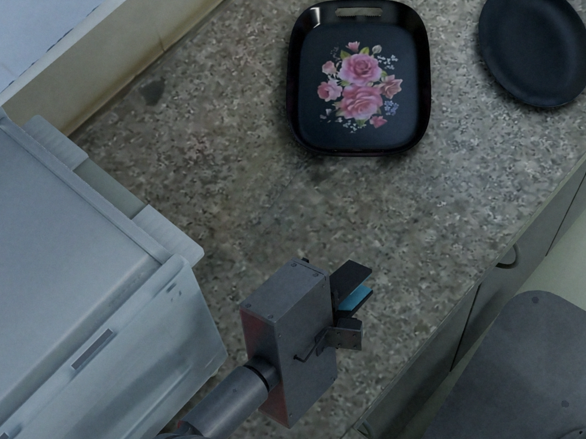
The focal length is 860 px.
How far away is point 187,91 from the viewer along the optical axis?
1303 mm

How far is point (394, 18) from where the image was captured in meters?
1.327

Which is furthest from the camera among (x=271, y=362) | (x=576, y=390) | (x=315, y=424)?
(x=576, y=390)

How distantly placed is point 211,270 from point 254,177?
0.503 ft

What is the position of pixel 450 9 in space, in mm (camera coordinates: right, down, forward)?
(246, -328, 1341)

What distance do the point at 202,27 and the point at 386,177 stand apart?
0.392 metres

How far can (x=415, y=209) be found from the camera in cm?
119.0

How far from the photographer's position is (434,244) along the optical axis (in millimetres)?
1165

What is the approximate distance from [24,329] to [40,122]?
0.255 metres

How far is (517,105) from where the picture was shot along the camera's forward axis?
4.118 feet

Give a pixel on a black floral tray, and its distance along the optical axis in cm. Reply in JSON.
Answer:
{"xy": [358, 87], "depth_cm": 128.3}

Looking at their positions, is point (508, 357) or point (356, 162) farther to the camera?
point (508, 357)

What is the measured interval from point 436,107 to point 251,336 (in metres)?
0.579

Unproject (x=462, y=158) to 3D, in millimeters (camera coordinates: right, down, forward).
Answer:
(241, -86, 1221)

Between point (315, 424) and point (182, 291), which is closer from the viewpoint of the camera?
point (182, 291)

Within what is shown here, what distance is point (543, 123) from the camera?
123.9cm

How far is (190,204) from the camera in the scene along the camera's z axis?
1.216 m

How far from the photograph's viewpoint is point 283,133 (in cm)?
125.9
